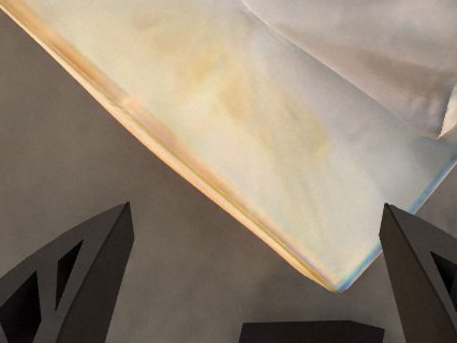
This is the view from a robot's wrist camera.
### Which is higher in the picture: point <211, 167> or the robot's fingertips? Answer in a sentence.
In the picture, point <211, 167> appears higher than the robot's fingertips.

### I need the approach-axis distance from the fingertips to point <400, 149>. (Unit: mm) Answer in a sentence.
The fingertips would draw even with point <400, 149> after a forward move of 51 millimetres.

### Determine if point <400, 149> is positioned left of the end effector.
no

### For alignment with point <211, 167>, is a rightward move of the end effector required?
no

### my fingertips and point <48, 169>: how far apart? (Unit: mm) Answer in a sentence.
Point <48, 169> is located 133 millimetres from the end effector's fingertips.

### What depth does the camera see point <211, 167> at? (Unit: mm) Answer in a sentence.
The scene depth at point <211, 167> is 200 millimetres.

